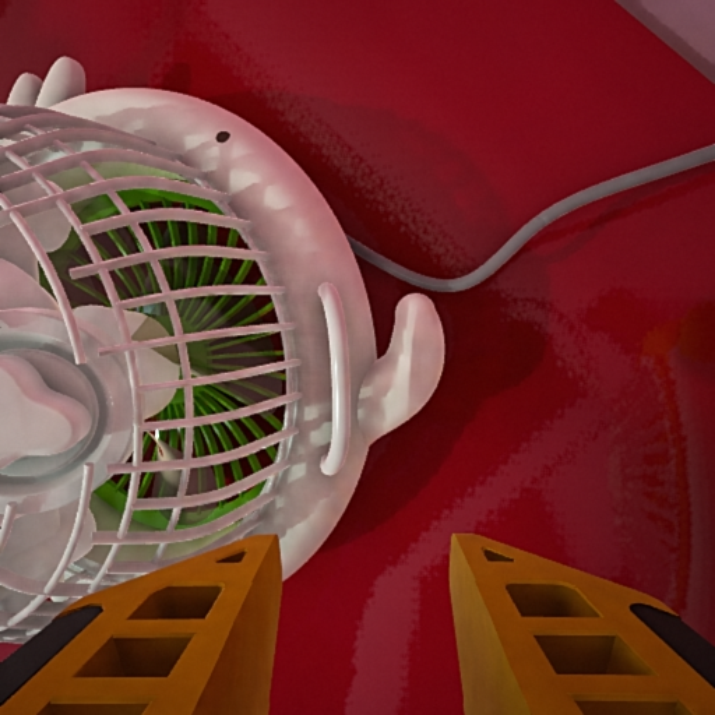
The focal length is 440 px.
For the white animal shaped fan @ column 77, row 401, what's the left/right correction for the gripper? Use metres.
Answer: Left by 0.077 metres
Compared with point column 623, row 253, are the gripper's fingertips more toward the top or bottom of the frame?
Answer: Bottom
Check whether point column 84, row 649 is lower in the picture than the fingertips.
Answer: Yes
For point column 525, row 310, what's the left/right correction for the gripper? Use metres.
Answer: Right by 0.077 metres
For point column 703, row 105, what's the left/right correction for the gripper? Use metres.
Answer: Right by 0.142 metres
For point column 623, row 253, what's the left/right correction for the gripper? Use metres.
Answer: Right by 0.116 metres
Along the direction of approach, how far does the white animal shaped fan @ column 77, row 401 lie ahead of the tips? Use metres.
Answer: ~0.032 metres
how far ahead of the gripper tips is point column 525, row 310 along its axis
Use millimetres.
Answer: ~135 millimetres
